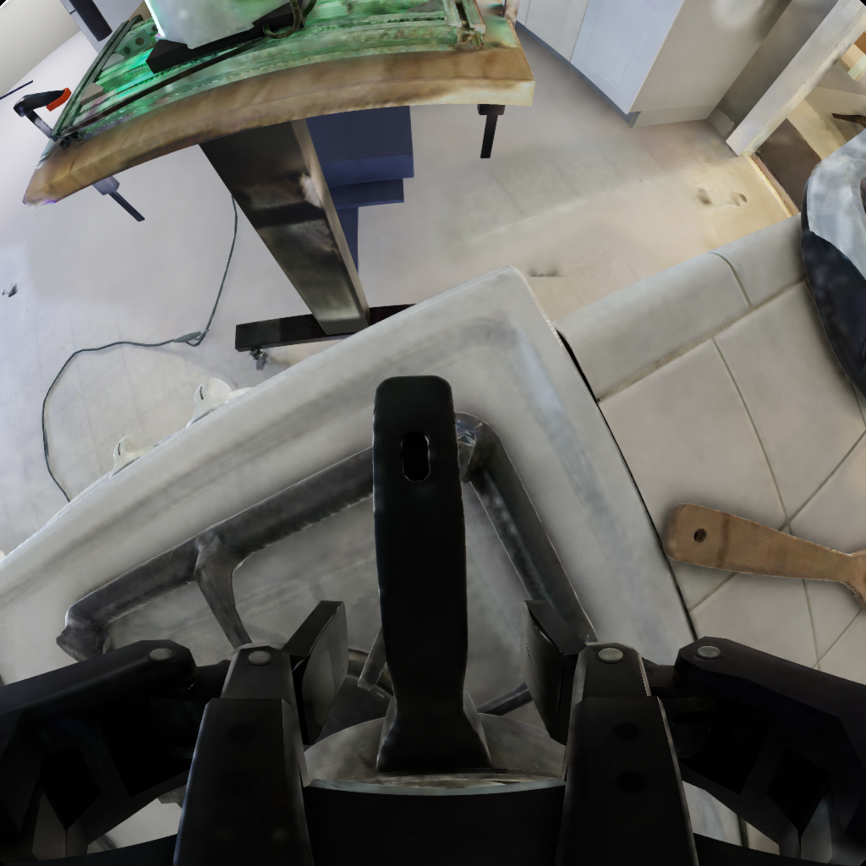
For the hand to aim right at point (578, 328), up or down according to its camera? Answer in a sentence.
Nudge it up.

The burner grate @ (143, 583) sideways from the fingers: how far? Tell me briefly.
Something like 13.9 cm to the left.

Is the wooden utensil sitting left or right of the fingertips? Tell me briefly.
Hmm, right.

From the hand camera, give the wooden utensil's vertical offset from the gripper centerline. Answer in a sentence.
The wooden utensil is 0.6 cm up.

wrist camera vertical offset from the tool axis to point (501, 365)
Tell me briefly.
Just 9.2 cm up.

Which way should I jog the tool to line it up with point (335, 351), left or right? Answer in a sentence.
That's left.

